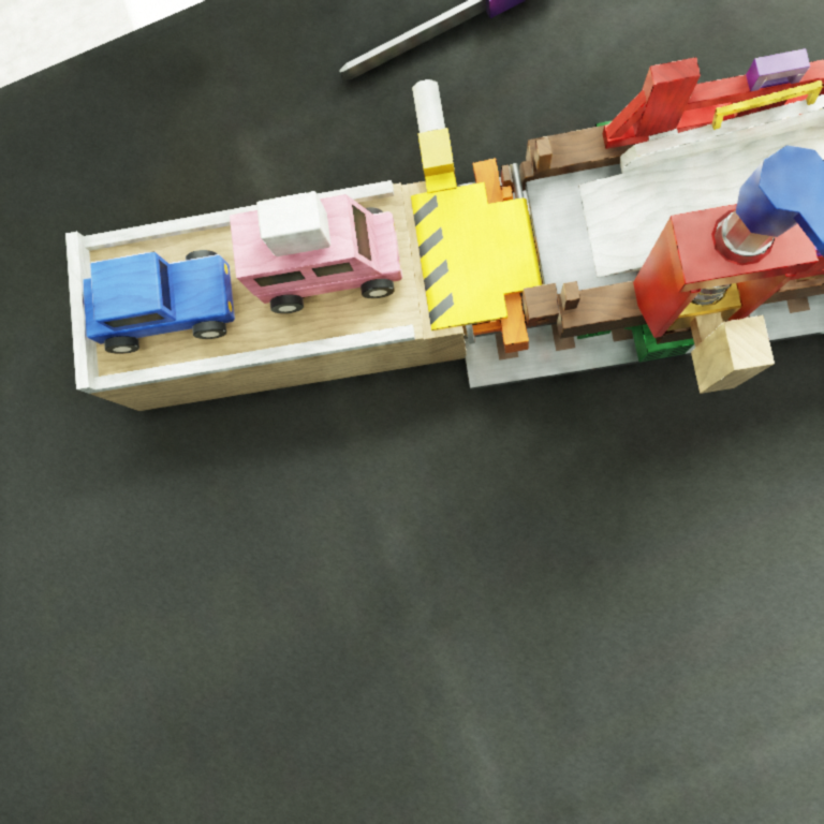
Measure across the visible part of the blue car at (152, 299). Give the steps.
True span ≈ 6.7 cm
Endpoints: (84, 311), (231, 287)
Apparent span = √((231 − 84)² + (311 − 287)²) = 149 px
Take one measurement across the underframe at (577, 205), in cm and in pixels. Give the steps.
True span ≈ 9.3 cm
Endpoints: (572, 131), (586, 334)
Apparent span = √((586 − 572)² + (334 − 131)²) = 203 px
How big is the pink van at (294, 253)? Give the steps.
True span ≈ 7.1 cm
Endpoints: (235, 263), (396, 236)
Apparent span = √((396 − 235)² + (263 − 236)²) = 163 px
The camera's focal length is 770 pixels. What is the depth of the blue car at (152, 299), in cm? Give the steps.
Depth = focal length × true span ÷ apparent span = 770 × 6.7 ÷ 149 = 34.6 cm
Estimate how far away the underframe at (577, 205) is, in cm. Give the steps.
Depth = focal length × true span ÷ apparent span = 770 × 9.3 ÷ 203 = 35.3 cm
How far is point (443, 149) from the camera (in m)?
0.35
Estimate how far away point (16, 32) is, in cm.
124.6
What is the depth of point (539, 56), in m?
0.42
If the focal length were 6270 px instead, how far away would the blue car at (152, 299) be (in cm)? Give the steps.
Depth = focal length × true span ÷ apparent span = 6270 × 6.7 ÷ 149 = 281.9 cm
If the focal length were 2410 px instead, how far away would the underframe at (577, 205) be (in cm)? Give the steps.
Depth = focal length × true span ÷ apparent span = 2410 × 9.3 ÷ 203 = 110.4 cm
